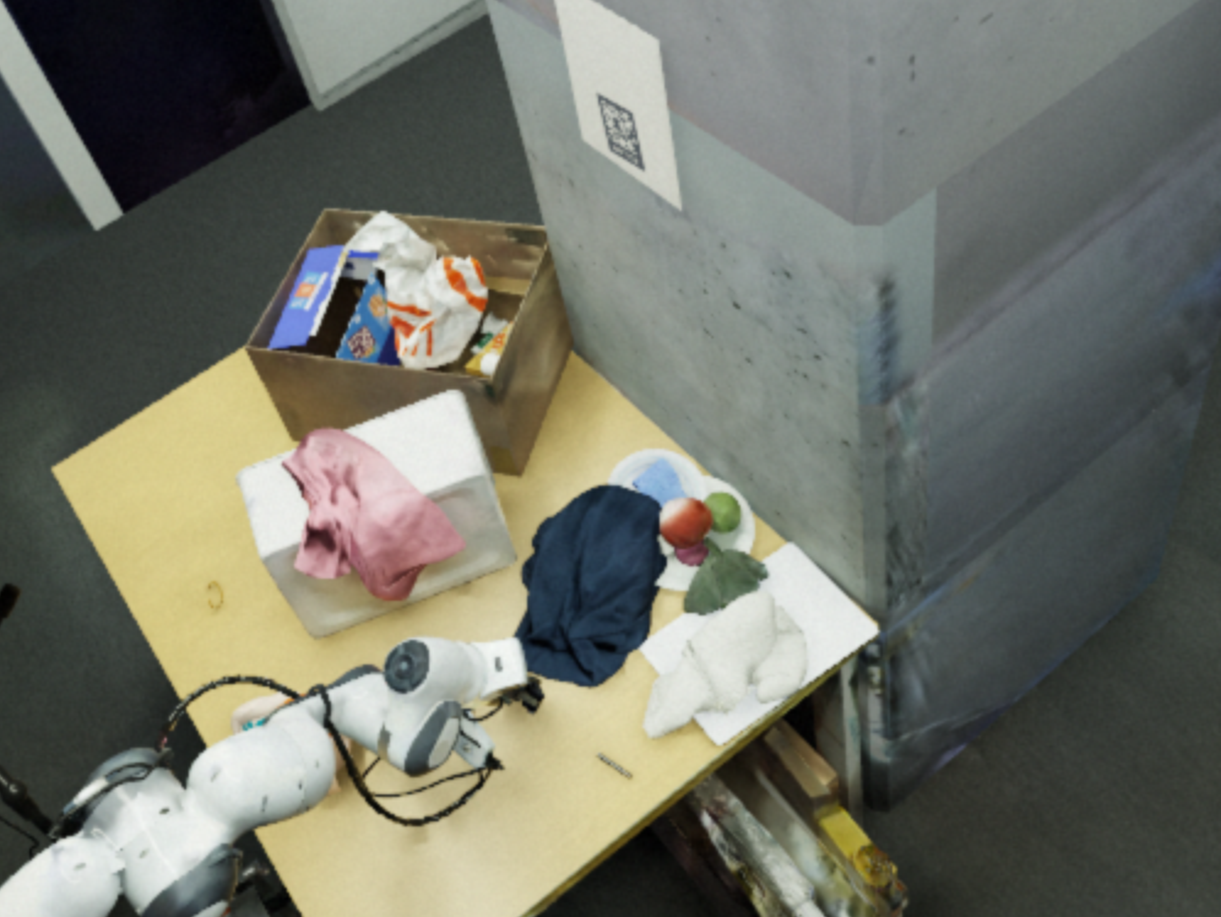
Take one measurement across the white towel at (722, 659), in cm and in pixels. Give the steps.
Real span ≈ 23.3 cm
Edge pixels: (654, 681), (803, 634)
Span in pixels = sqrt((803 - 654)^2 + (681 - 634)^2) = 156 px
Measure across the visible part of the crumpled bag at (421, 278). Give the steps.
Real span ≈ 28.5 cm
Edge pixels: (388, 213), (460, 352)
Span in pixels = sqrt((460 - 388)^2 + (352 - 213)^2) = 157 px
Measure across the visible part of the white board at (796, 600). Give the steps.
Real span ≈ 19.6 cm
Edge pixels: (767, 559), (840, 661)
Span in pixels = sqrt((840 - 767)^2 + (661 - 559)^2) = 125 px
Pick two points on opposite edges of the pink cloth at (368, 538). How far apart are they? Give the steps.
Real span ≈ 28.0 cm
Edge pixels: (284, 459), (415, 583)
Span in pixels = sqrt((415 - 284)^2 + (583 - 459)^2) = 180 px
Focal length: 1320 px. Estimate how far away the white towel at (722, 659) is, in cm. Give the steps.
Depth = focal length * real span / span in pixels = 1320 * 23.3 / 156 = 197.2 cm
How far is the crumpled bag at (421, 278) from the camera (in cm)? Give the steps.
Depth = focal length * real span / span in pixels = 1320 * 28.5 / 157 = 239.6 cm
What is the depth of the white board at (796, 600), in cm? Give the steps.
Depth = focal length * real span / span in pixels = 1320 * 19.6 / 125 = 207.0 cm
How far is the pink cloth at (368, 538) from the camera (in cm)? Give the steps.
Depth = focal length * real span / span in pixels = 1320 * 28.0 / 180 = 205.3 cm
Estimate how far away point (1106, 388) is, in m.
2.00
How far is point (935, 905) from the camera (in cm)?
235.1
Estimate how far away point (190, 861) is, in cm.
142.9
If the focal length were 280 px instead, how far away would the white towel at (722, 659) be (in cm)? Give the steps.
Depth = focal length * real span / span in pixels = 280 * 23.3 / 156 = 41.8 cm
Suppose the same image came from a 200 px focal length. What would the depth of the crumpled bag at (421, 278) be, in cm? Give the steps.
Depth = focal length * real span / span in pixels = 200 * 28.5 / 157 = 36.3 cm
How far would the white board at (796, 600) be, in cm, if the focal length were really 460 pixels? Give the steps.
Depth = focal length * real span / span in pixels = 460 * 19.6 / 125 = 72.1 cm
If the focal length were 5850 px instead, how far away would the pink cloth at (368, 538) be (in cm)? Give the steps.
Depth = focal length * real span / span in pixels = 5850 * 28.0 / 180 = 910.0 cm
